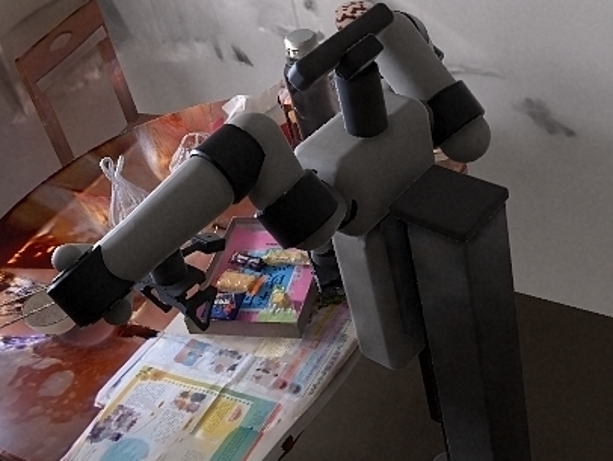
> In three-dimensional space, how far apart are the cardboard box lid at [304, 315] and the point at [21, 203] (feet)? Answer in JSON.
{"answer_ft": 2.9}
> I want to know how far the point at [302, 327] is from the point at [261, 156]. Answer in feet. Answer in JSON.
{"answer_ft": 2.2}
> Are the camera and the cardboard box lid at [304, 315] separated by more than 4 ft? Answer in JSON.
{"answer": true}
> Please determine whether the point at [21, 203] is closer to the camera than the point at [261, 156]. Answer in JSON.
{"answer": false}
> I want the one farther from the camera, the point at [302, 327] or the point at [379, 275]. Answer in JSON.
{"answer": "point at [302, 327]"}
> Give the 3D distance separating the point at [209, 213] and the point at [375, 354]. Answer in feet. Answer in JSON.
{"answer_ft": 1.5}
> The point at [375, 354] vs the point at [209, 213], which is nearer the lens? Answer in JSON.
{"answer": "point at [209, 213]"}
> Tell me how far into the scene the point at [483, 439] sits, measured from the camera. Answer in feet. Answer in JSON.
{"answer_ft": 4.8}
